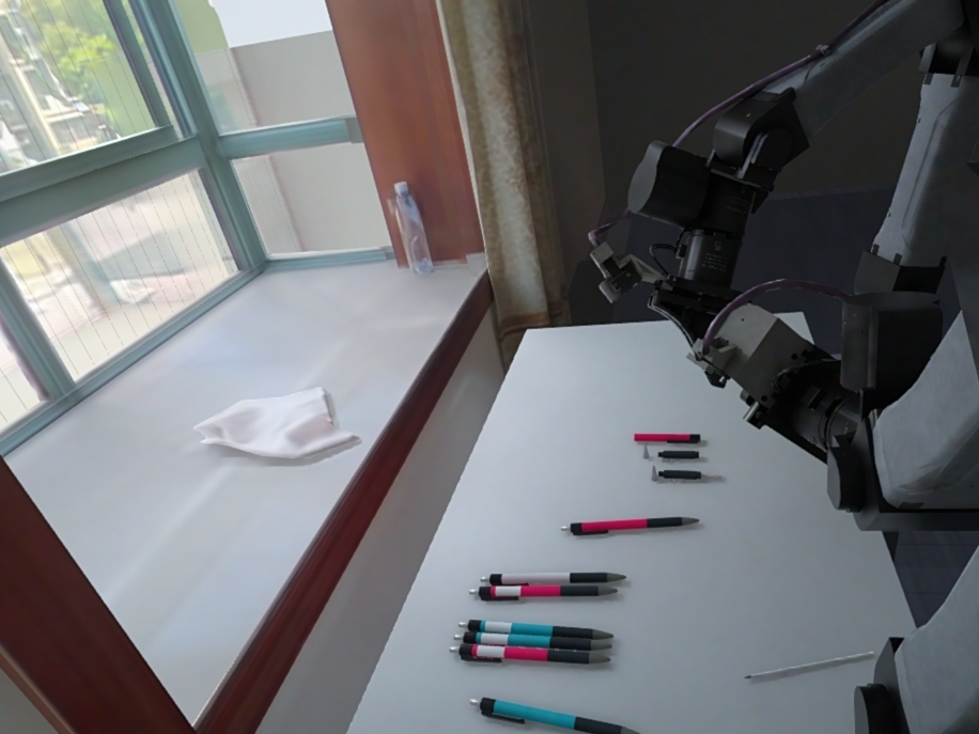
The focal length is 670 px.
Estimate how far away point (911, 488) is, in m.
0.339
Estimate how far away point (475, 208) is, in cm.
161.6
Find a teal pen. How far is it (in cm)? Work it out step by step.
Position in the image: (580, 642)
Edge pixels: (453, 637), (612, 646)
Size in pixels = sqrt((612 - 453)^2 + (646 - 637)^2) = 159 px
Actual size: about 14.2 cm
Distance from the camera = focal length * actual size / size in pixels = 670 * 14.2 / 159 = 59.8 cm
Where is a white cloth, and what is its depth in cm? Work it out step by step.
Position in the image: (272, 422)
Edge pixels: (200, 442), (333, 419)
Size in pixels = sqrt((333 - 200)^2 + (442 - 419)^2) = 135 px
Actual size: about 22.1 cm
Distance from the camera = focal length * actual size / size in pixels = 670 * 22.1 / 135 = 109.7 cm
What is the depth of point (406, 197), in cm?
172.2
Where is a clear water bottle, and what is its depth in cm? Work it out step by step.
Position in the image: (416, 247)
Edge pixels: (400, 182), (422, 273)
Size in pixels = sqrt((422 - 400)^2 + (273 - 182)^2) = 94 px
Actual size: about 23.6 cm
Distance from the camera = focal length * actual size / size in pixels = 670 * 23.6 / 94 = 168.2 cm
